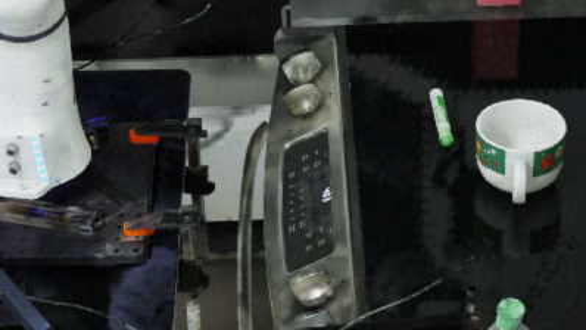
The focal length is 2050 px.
1. Width across the stove knob at column 299, row 100, please. [meters]
0.05
